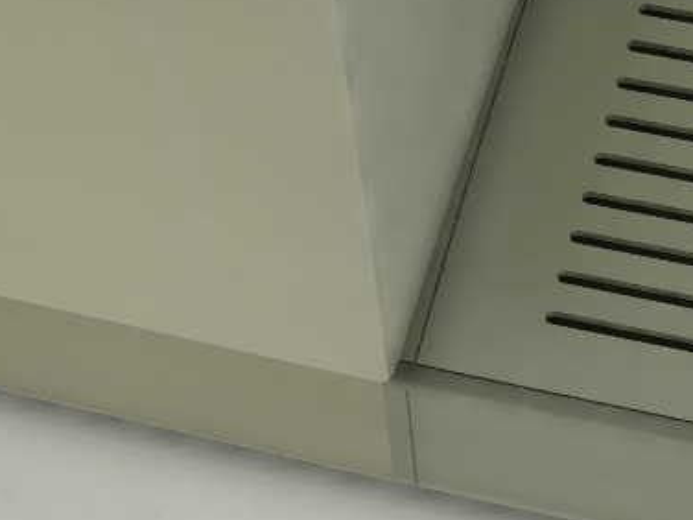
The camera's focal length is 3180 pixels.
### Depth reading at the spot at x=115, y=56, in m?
Around 0.360m.

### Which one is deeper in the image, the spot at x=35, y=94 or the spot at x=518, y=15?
The spot at x=518, y=15.

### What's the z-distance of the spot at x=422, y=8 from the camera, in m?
Around 0.381m.

